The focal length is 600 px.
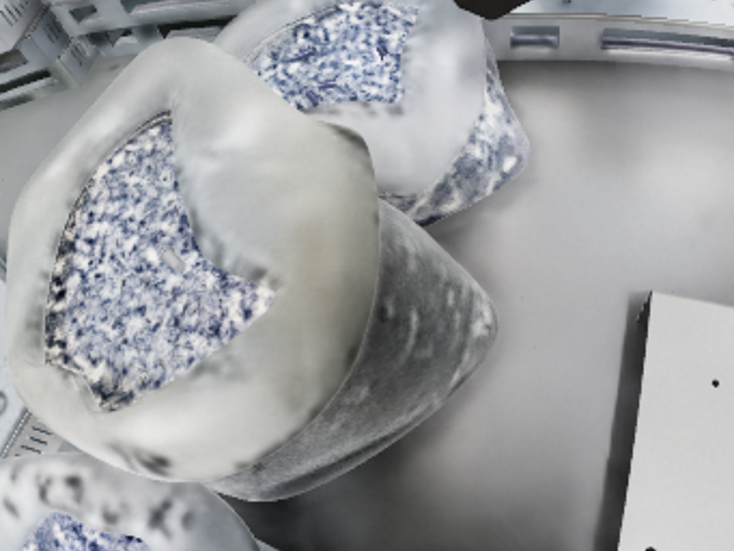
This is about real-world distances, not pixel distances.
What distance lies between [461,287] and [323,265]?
0.198 ft

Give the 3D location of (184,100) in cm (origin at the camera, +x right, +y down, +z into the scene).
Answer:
(-5.7, -5.5, 17.7)

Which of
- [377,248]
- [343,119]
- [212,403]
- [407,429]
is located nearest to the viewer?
[212,403]

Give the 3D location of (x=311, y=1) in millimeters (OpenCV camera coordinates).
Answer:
(-29, -125, 256)

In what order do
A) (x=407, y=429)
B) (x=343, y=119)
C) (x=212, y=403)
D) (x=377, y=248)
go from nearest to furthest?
1. (x=212, y=403)
2. (x=377, y=248)
3. (x=407, y=429)
4. (x=343, y=119)

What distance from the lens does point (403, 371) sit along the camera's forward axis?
0.167m

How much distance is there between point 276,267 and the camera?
14.8cm

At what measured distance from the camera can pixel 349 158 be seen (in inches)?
6.23

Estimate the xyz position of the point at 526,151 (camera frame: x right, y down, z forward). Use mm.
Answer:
(61, -51, 233)

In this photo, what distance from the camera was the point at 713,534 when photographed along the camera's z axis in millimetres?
135

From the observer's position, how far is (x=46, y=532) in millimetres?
160

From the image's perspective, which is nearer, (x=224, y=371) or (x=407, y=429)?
(x=224, y=371)

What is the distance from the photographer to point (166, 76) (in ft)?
0.619

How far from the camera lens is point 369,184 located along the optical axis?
157 mm

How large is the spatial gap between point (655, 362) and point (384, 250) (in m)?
0.086

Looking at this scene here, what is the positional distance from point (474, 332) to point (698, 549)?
0.316 feet

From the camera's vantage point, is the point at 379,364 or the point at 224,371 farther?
the point at 379,364

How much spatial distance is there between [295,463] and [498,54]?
201 mm

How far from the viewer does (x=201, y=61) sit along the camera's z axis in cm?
18.7

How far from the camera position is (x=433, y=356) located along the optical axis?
0.574 ft

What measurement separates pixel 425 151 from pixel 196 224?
0.278 feet

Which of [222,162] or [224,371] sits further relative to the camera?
[222,162]
